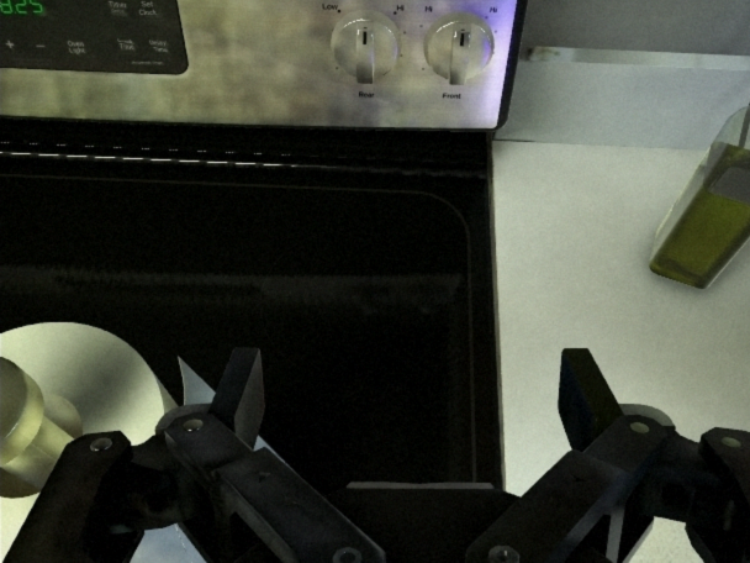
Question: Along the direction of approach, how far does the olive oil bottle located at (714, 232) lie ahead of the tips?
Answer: 35.4 centimetres in the pointing direction.

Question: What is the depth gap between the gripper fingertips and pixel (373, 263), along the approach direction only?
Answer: It's 41.6 centimetres.

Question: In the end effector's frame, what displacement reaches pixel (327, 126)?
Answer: Pixel (327, 126) is 6.0 centimetres to the left, 1.0 centimetres up and 38.0 centimetres forward.

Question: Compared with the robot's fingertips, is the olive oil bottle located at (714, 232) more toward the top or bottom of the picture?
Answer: The olive oil bottle located at (714, 232) is nearer the top of the picture than the robot's fingertips.

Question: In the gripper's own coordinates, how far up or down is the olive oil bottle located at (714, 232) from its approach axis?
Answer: In the end effector's frame, the vertical correction needed to align with the olive oil bottle located at (714, 232) is 7.3 centimetres down.

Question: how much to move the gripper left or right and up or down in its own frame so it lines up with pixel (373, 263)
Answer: The alignment correction needed for pixel (373, 263) in the gripper's frame is 2.5 centimetres to the left and 12.2 centimetres down.

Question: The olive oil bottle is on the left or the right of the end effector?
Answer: Confirmed: right.

